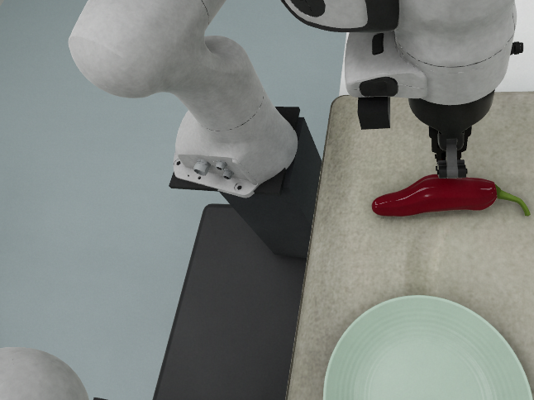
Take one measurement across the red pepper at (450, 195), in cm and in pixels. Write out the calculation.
Actual size ≈ 14.9 cm
Opposite edges: (381, 195), (513, 195)
Apparent size = 513 - 381 = 132 px
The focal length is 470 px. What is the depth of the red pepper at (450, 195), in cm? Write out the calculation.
Distance from the camera = focal length * actual size / apparent size = 470 * 14.9 / 132 = 53.1 cm
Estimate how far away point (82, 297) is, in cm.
151.5
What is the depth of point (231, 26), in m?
2.02
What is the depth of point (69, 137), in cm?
189.0
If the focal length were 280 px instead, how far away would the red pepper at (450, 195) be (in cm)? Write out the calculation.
Distance from the camera = focal length * actual size / apparent size = 280 * 14.9 / 132 = 31.6 cm
